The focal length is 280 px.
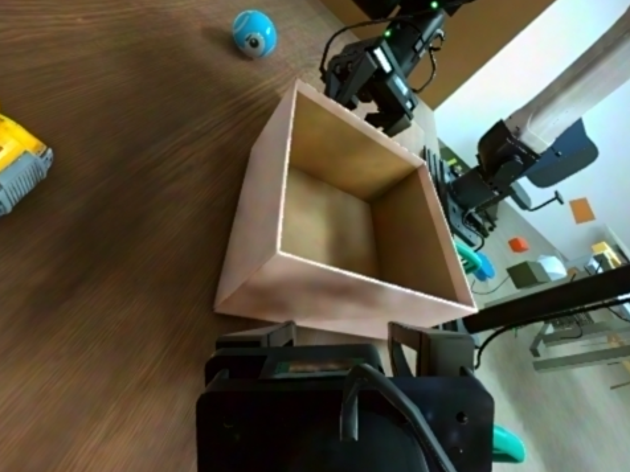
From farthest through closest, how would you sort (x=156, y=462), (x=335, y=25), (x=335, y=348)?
(x=335, y=25) > (x=156, y=462) > (x=335, y=348)

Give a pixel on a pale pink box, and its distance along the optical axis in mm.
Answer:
[348,187], 357 mm

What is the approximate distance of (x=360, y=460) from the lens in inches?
3.16

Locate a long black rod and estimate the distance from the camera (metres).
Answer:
[594, 308], 0.242 metres

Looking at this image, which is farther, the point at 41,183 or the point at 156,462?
the point at 41,183

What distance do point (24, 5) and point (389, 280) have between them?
0.423 m

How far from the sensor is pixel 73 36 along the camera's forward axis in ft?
0.826

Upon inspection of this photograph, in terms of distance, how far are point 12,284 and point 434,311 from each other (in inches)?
10.37

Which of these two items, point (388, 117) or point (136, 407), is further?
point (388, 117)

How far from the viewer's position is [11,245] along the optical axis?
0.174 metres

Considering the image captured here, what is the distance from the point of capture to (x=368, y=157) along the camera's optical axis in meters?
0.314

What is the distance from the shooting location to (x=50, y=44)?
237 mm

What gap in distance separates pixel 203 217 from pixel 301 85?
14.7 cm

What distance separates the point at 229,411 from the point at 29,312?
0.451 feet

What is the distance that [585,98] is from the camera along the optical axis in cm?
30.2

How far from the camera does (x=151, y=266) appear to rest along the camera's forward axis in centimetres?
20.7

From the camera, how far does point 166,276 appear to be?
20.9cm

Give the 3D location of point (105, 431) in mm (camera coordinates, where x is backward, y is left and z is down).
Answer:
(-165, 103, 96)

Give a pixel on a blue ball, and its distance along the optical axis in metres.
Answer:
(250, 31), 0.352 metres

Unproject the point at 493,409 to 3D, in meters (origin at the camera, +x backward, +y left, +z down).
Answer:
(-0.096, -0.062, 0.057)
